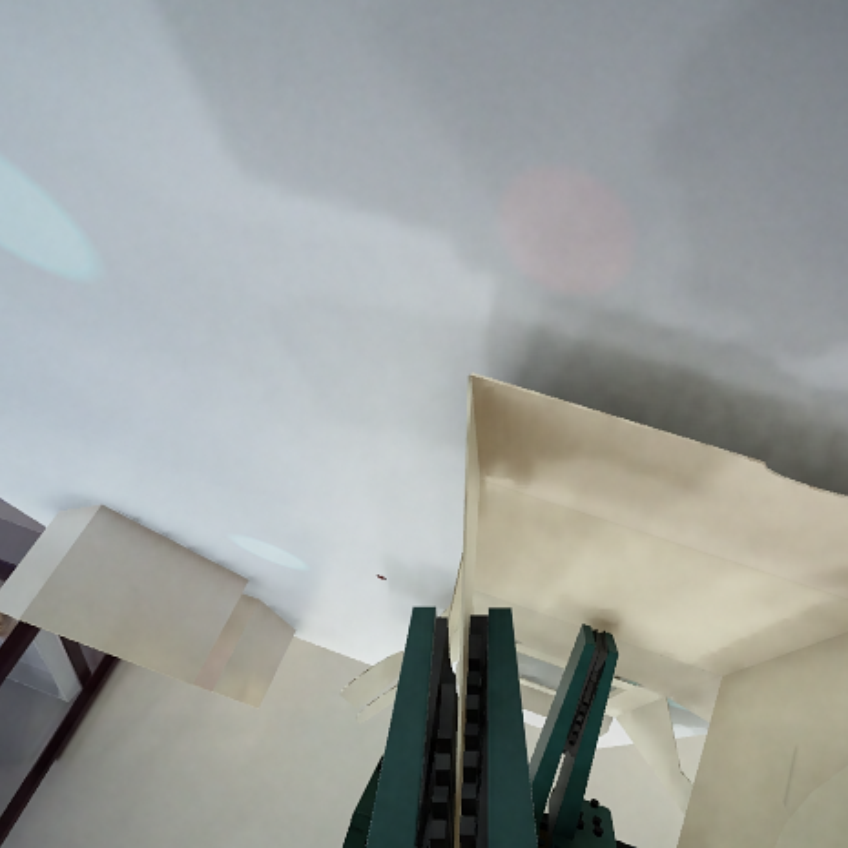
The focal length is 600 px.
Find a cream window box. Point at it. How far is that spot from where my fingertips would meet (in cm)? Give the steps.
Where the fingertips would meet: pixel (463, 652), depth ≈ 11.2 cm
Cream window box: pixel (146, 606), depth ≈ 41.9 cm
Ahead = object depth - fingertip depth = 41.9 - 11.2 = 30.7 cm
Right of the fingertips ≈ -23.4 cm
Down from the fingertips ≈ 9.2 cm
Distance = √(ahead² + right² + down²) = √(30.7² + (-23.4)² + 9.2²) = 39.7 cm
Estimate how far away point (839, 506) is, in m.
0.104
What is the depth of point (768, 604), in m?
0.187
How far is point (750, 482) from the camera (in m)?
0.107
